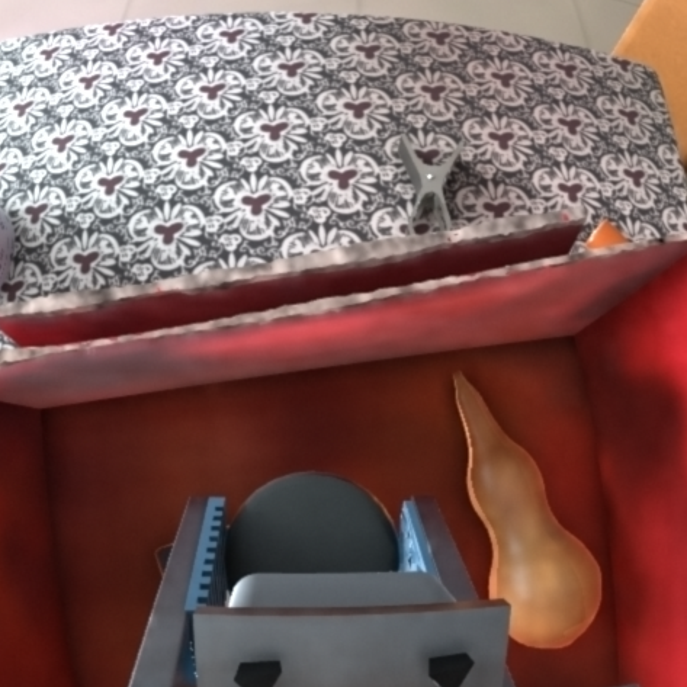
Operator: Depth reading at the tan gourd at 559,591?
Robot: around 20.0 centimetres
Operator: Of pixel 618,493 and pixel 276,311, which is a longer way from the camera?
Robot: pixel 618,493
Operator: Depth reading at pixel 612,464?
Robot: around 25.0 centimetres
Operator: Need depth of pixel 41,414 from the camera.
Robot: around 25.8 centimetres
